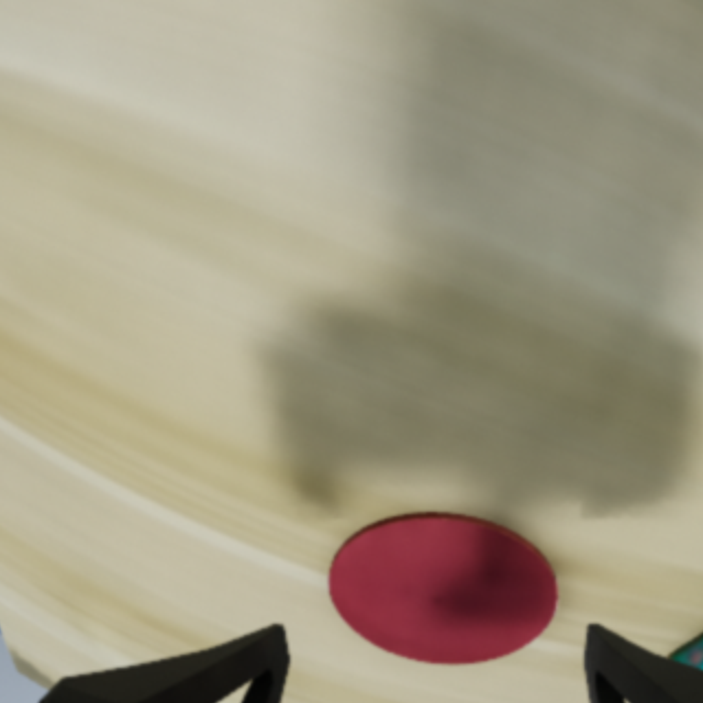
[request] How far are the red round coaster located at (453, 594) and pixel (220, 671) from each other? Use centimeters. No need to be exact.
[reply] about 11 cm
[request] Tell me how far into the scene pixel (97, 688) sits, measured from the camera. Use centimeters. No need to be exact.
[reply] about 8 cm
[request] How far from the camera would you say pixel (242, 666) is? Use centimeters. No need to be exact.
[reply] about 12 cm
[request] Give me the range from the camera to pixel (387, 611). Use centimeters. No need to be exact.
[reply] about 21 cm
